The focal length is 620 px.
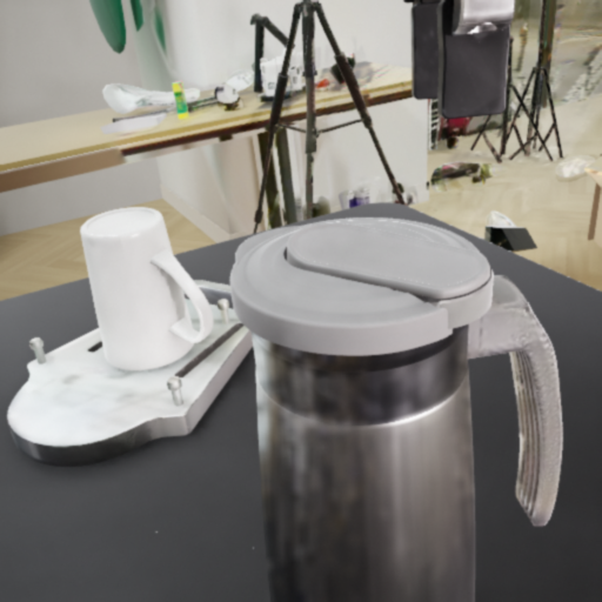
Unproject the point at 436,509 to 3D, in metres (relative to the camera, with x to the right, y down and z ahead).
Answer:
(0.048, 0.074, 0.220)

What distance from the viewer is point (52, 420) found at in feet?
1.656

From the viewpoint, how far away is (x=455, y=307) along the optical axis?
0.183 m

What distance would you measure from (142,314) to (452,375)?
377mm

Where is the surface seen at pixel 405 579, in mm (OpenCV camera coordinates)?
(38, 101, 227)

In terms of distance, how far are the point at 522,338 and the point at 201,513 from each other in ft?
0.943

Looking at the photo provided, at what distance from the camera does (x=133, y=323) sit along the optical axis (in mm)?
535

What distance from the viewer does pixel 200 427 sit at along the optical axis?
51.4 cm

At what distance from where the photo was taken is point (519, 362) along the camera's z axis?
0.248 metres

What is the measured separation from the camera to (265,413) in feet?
0.733

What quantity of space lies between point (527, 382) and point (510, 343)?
0.106ft

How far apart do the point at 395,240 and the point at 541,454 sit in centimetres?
11.3

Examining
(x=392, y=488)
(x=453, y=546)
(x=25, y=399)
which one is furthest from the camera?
(x=25, y=399)

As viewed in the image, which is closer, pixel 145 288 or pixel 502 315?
pixel 502 315

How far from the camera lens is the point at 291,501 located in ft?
0.740

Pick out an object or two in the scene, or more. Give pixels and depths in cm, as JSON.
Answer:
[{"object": "light grey lid", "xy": [279, 271], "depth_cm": 20.6}, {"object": "mug", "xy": [154, 333], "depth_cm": 54.4}, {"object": "white slab", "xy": [94, 416], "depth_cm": 50.4}]

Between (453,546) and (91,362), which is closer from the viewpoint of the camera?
(453,546)

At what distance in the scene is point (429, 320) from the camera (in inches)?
7.12
